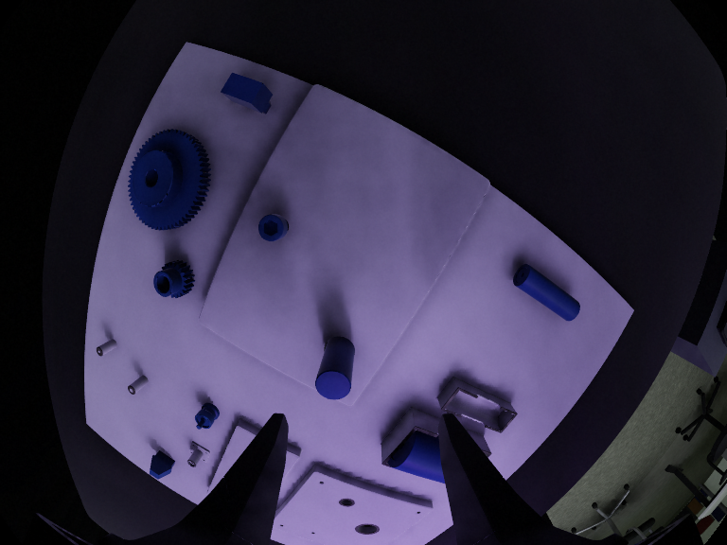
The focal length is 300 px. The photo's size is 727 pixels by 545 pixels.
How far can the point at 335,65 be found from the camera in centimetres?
14.8

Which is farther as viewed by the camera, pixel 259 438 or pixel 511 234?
pixel 511 234

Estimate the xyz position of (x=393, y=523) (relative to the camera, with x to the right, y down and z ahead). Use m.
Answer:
(0.026, 0.220, 0.198)

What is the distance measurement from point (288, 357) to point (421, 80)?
0.583 feet

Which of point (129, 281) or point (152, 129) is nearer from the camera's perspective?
point (152, 129)

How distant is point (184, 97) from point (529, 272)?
0.23 metres

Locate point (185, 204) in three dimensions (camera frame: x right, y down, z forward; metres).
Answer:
(-0.103, -0.039, 0.149)

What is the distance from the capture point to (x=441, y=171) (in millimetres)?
141

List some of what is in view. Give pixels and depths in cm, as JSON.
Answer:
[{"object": "blue peg", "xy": [335, 379], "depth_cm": 12.4}, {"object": "small blue fastener", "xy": [274, 223], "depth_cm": 13.7}, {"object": "blue round disc", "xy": [174, 161], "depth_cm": 13.9}, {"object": "small blue stepped cylinder", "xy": [210, 411], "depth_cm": 18.0}, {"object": "small blue gear", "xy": [182, 278], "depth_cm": 15.7}]

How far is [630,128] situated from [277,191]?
25.8 centimetres

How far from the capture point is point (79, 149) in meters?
0.16

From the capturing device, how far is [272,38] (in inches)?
5.67

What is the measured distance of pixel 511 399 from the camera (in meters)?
0.18

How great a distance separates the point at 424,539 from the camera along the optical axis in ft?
0.71

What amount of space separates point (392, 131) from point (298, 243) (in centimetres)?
7.4

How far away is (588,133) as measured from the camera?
15.1 cm

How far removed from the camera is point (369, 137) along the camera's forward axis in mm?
138
